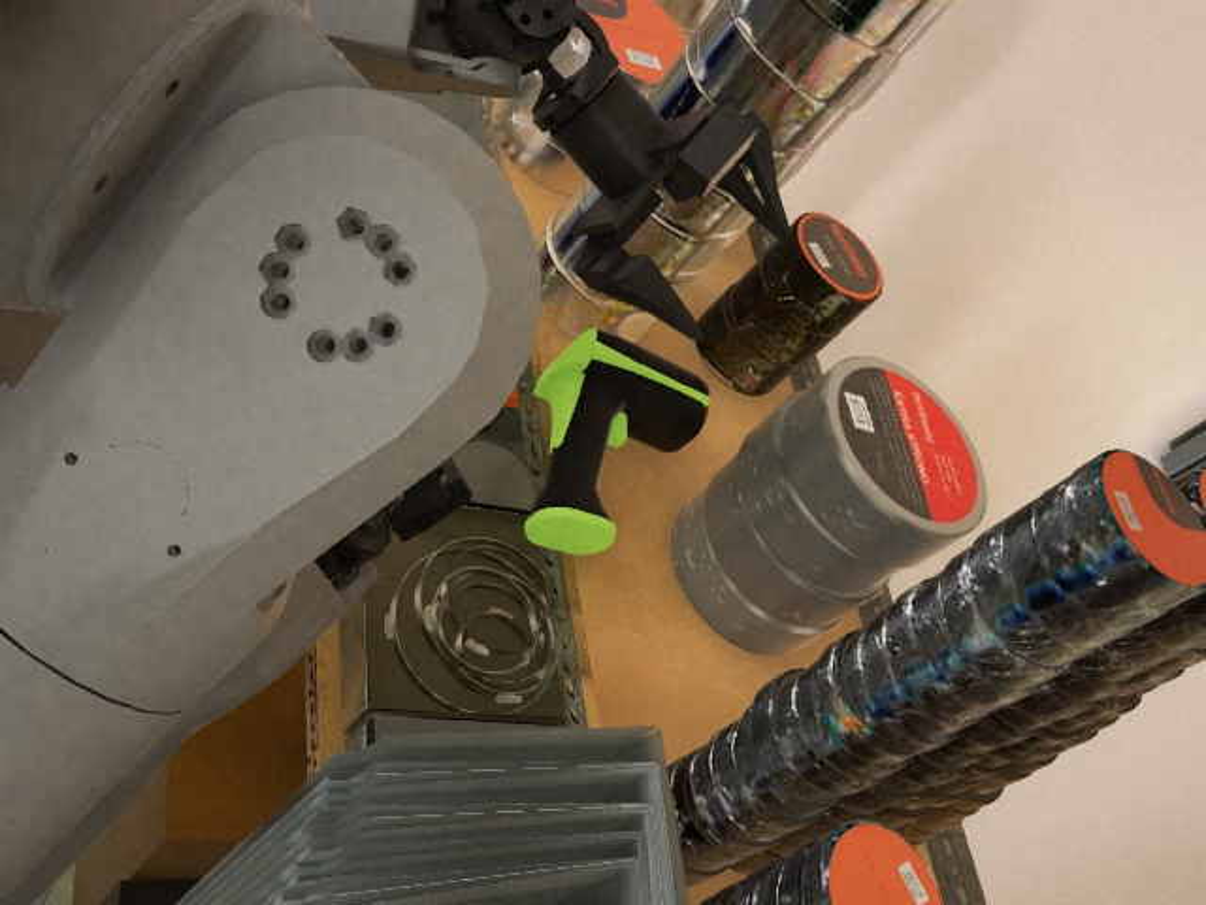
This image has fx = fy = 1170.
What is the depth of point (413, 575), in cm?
139.5
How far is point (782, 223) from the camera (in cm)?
74.7
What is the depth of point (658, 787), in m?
0.670
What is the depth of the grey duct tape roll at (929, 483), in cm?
79.6
